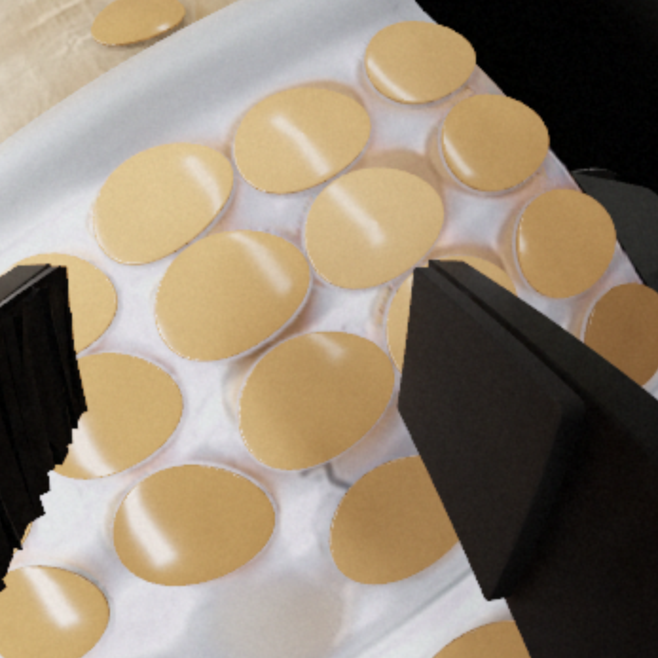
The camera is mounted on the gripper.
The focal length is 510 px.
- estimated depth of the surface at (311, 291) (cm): 15.6
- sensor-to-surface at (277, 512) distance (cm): 14.5
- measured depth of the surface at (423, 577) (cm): 14.9
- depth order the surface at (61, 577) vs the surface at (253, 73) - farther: surface at (253, 73)
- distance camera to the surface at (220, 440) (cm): 14.6
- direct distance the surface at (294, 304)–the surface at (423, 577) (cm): 9.6
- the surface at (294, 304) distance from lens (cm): 15.2
